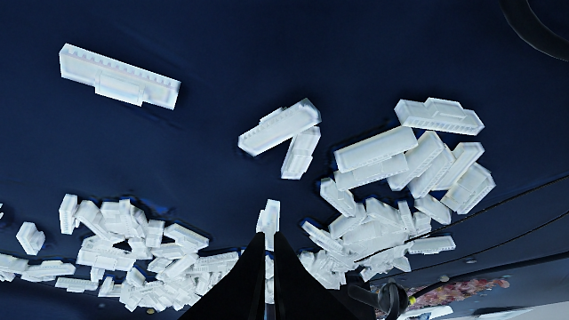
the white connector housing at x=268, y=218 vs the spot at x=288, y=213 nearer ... the white connector housing at x=268, y=218
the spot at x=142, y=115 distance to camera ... 3.9 inches
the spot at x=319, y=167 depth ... 5.0 inches
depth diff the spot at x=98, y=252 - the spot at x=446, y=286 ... -5.8 inches
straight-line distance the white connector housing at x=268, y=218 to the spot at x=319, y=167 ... 1.6 inches
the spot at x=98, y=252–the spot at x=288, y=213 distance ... 4.4 inches
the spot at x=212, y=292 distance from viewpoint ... 2.6 inches
